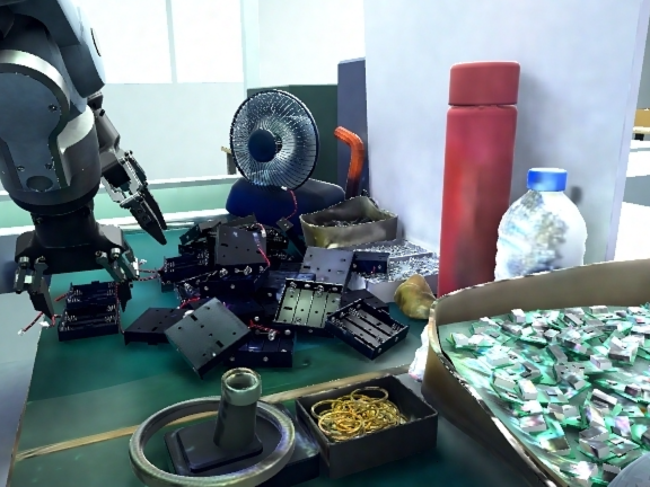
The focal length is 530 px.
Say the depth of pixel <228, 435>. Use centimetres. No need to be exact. The depth is 33 centimeters.
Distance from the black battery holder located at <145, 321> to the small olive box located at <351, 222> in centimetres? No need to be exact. It's about 42 centimeters.
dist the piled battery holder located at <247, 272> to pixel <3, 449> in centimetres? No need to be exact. Close to 133 centimeters.
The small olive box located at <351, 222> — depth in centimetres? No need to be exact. 87 centimeters.
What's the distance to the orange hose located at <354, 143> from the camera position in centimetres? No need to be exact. The orange hose located at <354, 143> sits about 89 centimeters away.
